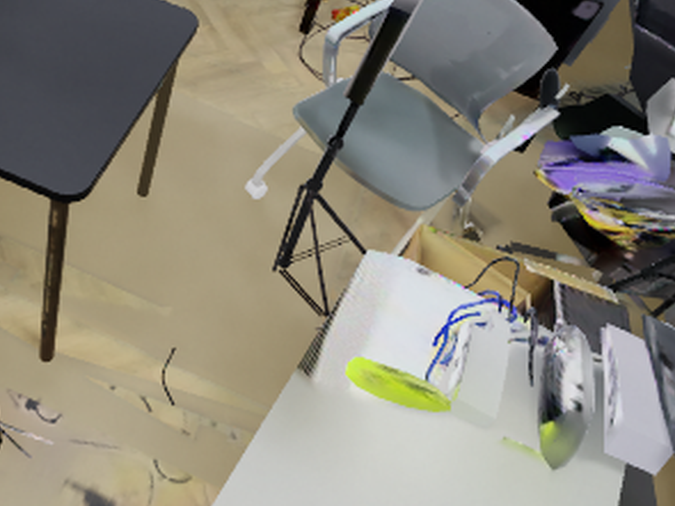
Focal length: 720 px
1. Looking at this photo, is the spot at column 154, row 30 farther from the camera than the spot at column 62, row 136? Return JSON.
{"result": true}
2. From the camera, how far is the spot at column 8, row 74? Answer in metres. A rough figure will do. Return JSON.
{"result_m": 1.4}
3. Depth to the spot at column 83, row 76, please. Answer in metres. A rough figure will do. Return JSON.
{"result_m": 1.5}
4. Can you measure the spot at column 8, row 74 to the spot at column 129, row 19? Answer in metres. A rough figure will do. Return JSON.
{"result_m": 0.4}
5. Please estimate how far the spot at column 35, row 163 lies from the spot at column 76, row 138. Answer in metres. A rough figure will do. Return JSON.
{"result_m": 0.1}
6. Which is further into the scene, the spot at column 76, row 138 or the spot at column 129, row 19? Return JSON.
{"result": "spot at column 129, row 19"}
